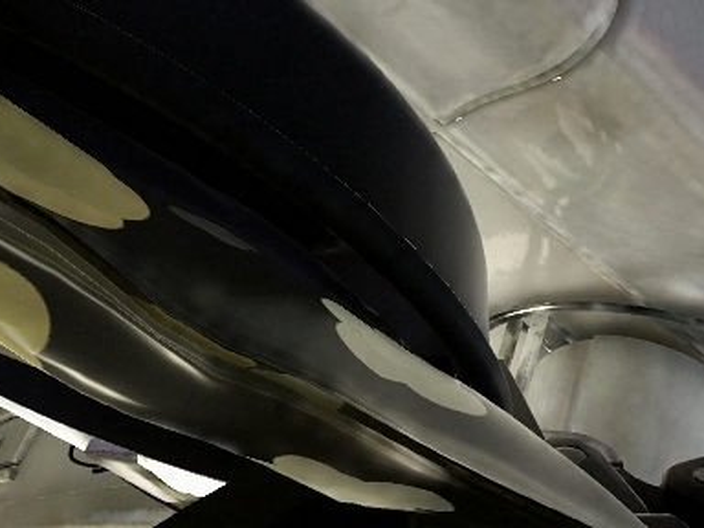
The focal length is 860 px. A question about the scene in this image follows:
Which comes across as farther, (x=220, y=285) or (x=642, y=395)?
(x=642, y=395)

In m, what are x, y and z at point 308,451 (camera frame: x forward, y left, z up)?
(0.072, 0.004, -0.016)

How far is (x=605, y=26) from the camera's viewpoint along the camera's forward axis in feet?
0.60

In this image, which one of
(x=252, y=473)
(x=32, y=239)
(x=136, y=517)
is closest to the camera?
(x=32, y=239)

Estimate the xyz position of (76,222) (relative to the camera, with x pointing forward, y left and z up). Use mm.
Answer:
(69, 22, 3)

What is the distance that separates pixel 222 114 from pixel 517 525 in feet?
0.16

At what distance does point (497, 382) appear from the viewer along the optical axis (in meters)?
0.12

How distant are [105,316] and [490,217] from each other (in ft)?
0.63

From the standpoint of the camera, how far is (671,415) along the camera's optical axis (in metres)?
0.26

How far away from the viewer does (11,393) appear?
238 mm

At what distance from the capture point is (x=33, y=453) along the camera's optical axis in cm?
156.9

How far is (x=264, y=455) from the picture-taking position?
7.5cm

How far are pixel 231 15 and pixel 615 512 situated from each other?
7.0 cm

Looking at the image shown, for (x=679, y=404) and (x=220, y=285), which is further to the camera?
(x=679, y=404)

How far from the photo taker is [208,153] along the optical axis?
0.647ft

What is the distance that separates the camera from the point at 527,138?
0.21 metres
